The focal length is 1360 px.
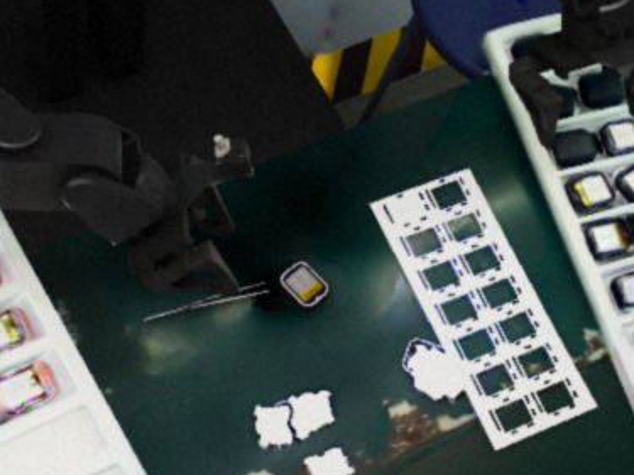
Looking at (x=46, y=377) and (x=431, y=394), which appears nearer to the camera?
(x=46, y=377)

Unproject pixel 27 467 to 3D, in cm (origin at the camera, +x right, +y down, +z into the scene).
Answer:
(-24.8, 19.7, 116.8)

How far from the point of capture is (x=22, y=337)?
121.0cm

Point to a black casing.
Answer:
(303, 279)

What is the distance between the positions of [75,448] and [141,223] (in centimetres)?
21.1

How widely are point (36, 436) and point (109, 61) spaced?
86.9 cm

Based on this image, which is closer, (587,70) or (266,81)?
(587,70)

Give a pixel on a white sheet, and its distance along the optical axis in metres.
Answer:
(406, 212), 1.392 metres

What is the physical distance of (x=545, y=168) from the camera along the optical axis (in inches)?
55.76

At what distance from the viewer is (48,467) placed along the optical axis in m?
1.171

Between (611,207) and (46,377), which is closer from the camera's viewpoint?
(46,377)

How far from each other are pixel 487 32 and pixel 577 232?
0.249 meters

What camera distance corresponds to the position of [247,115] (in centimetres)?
198.4

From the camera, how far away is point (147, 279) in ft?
3.813

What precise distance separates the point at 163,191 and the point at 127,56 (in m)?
0.844

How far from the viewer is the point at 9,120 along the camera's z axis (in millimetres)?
1084

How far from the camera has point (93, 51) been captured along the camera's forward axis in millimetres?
1996

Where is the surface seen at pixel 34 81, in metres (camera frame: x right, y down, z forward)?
(-0.403, -0.222, 1.961)

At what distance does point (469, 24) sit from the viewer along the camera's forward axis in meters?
1.847
